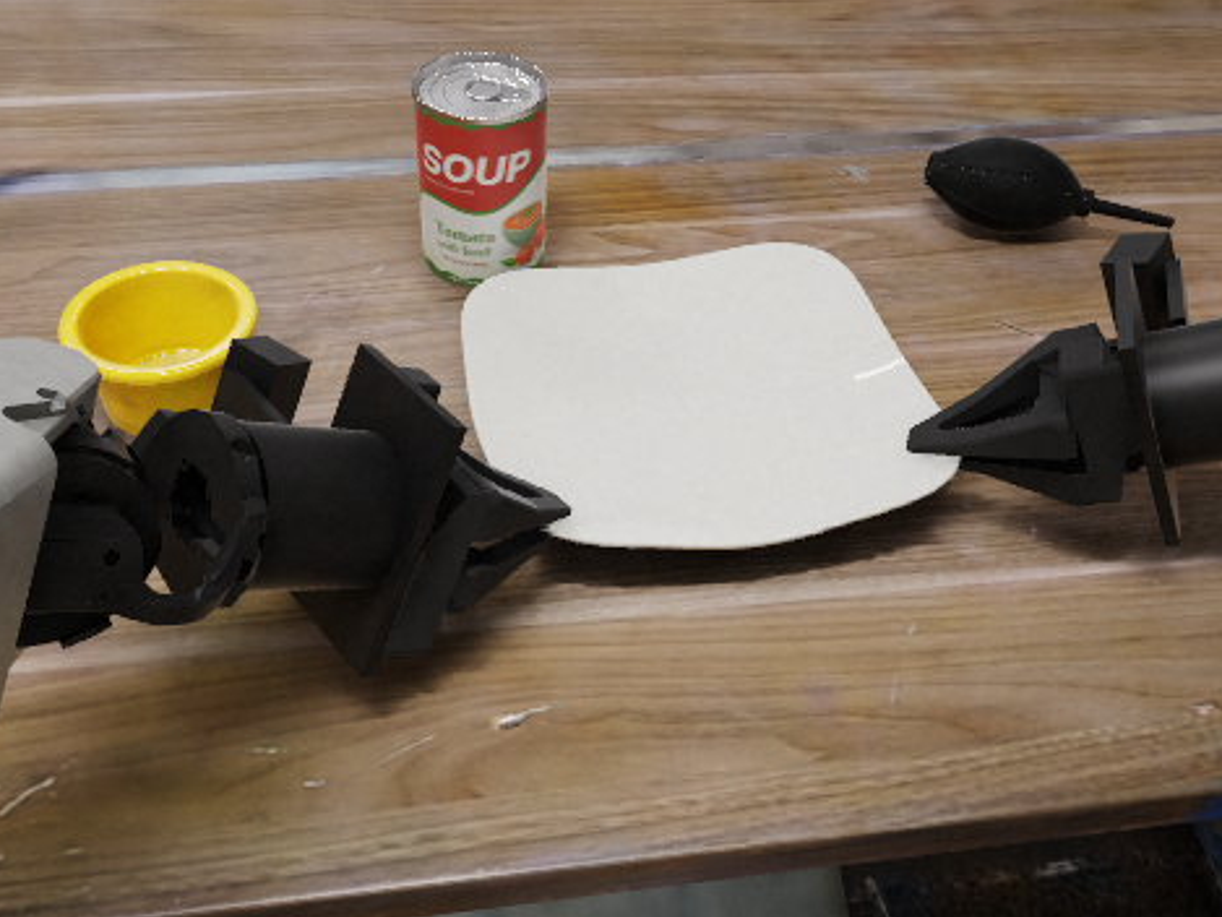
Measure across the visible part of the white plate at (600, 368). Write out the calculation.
Physical span ≈ 21.2 cm
Edge pixels: (474, 426), (916, 378)
Apparent span = √((916 - 474)² + (426 - 378)²) = 445 px
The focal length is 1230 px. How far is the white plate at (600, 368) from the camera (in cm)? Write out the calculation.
Distance = focal length × physical span / apparent span = 1230 × 21.2 / 445 = 58.6 cm
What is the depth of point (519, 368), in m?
0.598
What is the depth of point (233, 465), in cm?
37.9
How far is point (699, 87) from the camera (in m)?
0.826
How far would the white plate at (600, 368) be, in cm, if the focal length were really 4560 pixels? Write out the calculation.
Distance = focal length × physical span / apparent span = 4560 × 21.2 / 445 = 217.2 cm
